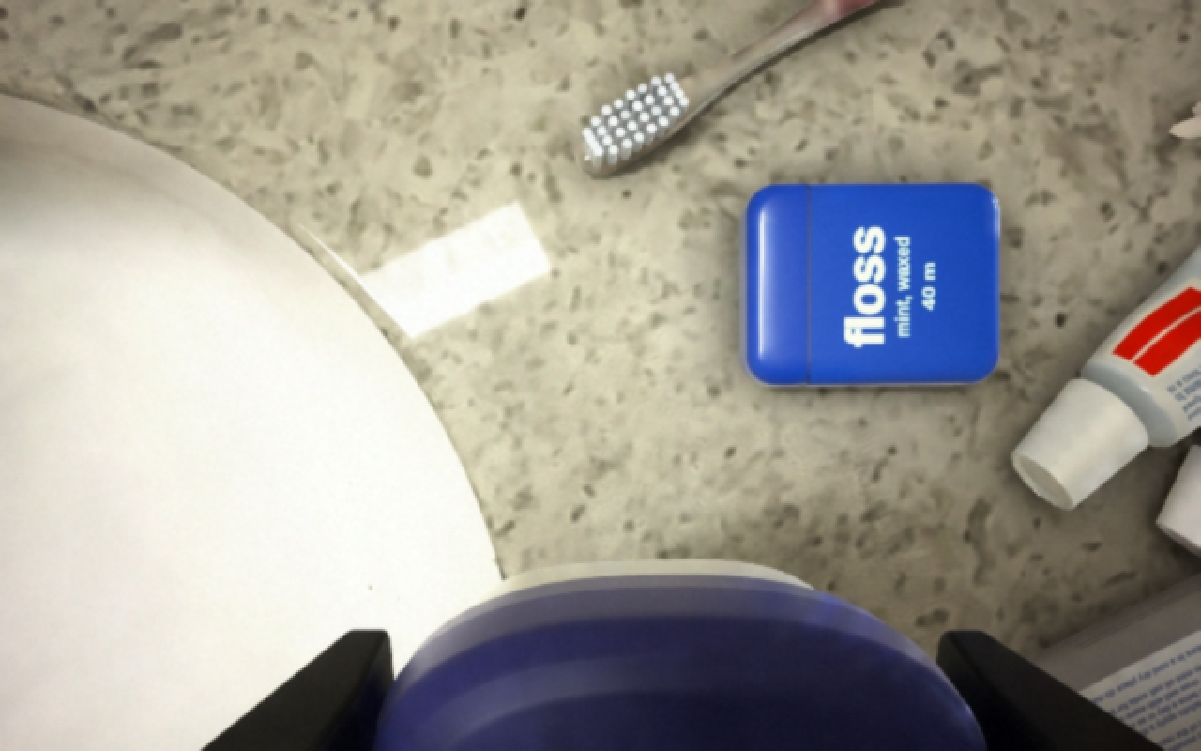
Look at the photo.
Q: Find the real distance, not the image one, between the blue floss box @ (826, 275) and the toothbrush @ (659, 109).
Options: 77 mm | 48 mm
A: 48 mm
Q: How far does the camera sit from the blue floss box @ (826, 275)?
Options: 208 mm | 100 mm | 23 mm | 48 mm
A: 208 mm
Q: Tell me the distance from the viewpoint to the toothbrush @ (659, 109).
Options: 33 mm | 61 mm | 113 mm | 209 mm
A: 209 mm
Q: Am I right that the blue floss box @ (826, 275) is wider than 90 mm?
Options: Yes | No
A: No
